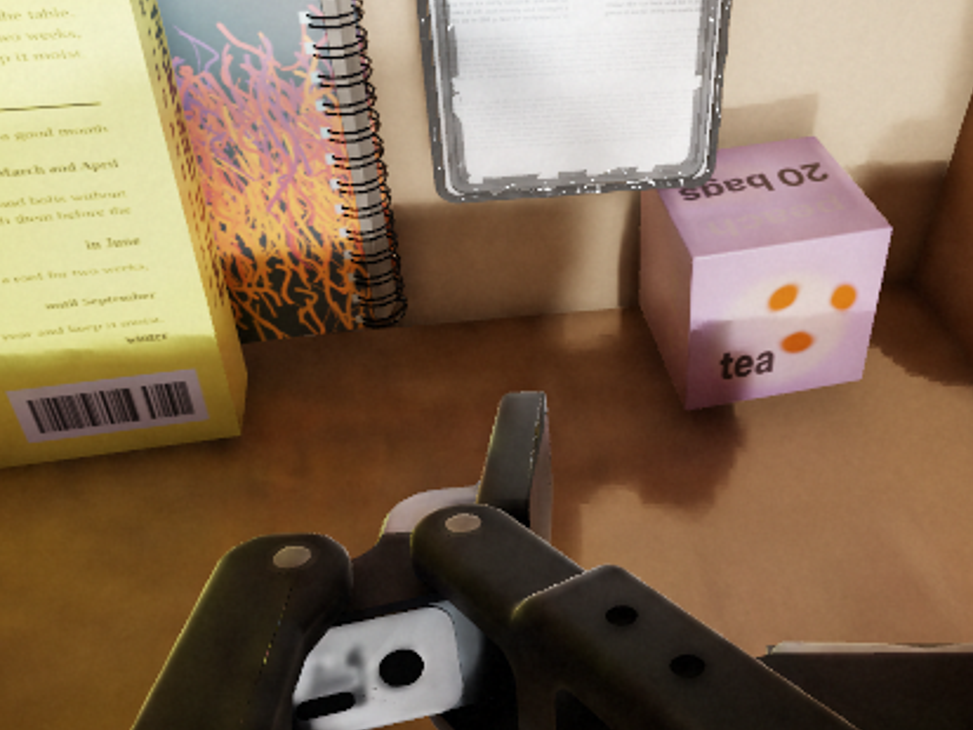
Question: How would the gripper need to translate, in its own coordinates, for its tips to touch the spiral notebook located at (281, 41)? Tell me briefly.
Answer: 121 millimeters left, 53 millimeters up and 118 millimeters forward.

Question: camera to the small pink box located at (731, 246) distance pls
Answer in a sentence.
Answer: It's 291 millimeters away.

